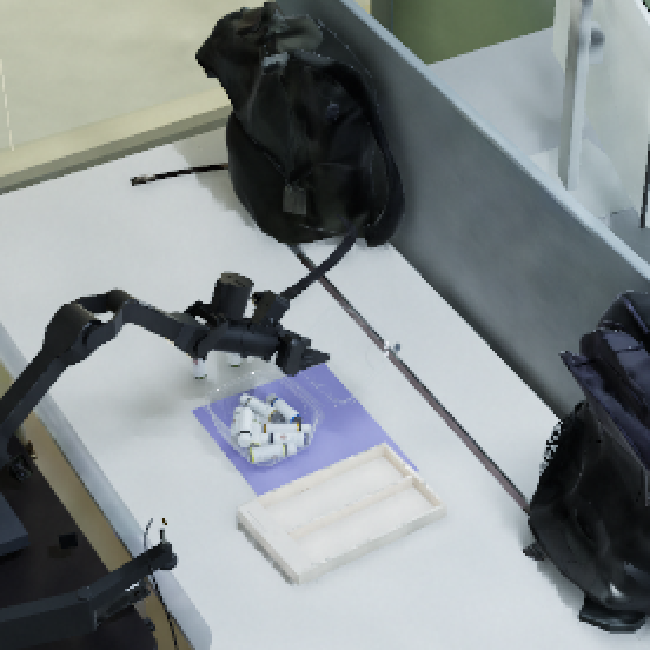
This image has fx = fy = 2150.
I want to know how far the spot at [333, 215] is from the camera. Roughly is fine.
13 feet, roughly.
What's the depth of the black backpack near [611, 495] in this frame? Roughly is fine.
Somewhere near 11 feet.
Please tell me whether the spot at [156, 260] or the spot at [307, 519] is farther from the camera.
The spot at [156, 260], it's more distant.
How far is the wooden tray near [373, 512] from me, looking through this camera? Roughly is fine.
The depth is 11 feet.
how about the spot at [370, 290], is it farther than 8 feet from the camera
Yes.
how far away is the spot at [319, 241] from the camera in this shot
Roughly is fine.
Its depth is about 13 feet.
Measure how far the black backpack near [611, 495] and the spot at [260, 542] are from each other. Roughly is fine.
Looks like 2 feet.
